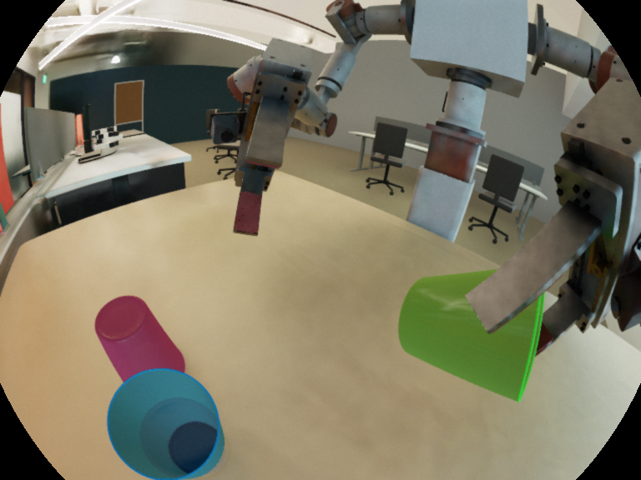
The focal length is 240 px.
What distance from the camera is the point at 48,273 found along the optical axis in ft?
0.765

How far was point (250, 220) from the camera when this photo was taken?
21.1 cm

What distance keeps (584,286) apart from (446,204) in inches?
18.74

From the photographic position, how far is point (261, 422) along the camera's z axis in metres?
0.166

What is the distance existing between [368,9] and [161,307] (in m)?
0.862

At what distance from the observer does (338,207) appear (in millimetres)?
618

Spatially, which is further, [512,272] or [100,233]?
[100,233]

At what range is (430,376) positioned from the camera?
222mm

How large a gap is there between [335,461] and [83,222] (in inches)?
27.43

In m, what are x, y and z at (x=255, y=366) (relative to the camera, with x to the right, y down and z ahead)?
(-0.066, 0.129, 0.218)

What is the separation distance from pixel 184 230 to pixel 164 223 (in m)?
0.067

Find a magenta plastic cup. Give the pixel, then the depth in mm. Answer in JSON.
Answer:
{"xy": [122, 319], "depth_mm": 142}

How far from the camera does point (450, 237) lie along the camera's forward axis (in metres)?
0.556

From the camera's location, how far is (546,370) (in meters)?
0.205

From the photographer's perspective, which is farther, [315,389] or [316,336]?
[316,336]

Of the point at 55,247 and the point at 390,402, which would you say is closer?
the point at 390,402

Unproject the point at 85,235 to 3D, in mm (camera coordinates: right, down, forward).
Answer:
(-517, -10, 353)

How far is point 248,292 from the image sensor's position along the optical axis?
31.1 centimetres

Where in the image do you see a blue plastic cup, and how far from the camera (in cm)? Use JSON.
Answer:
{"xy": [156, 420], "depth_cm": 11.2}
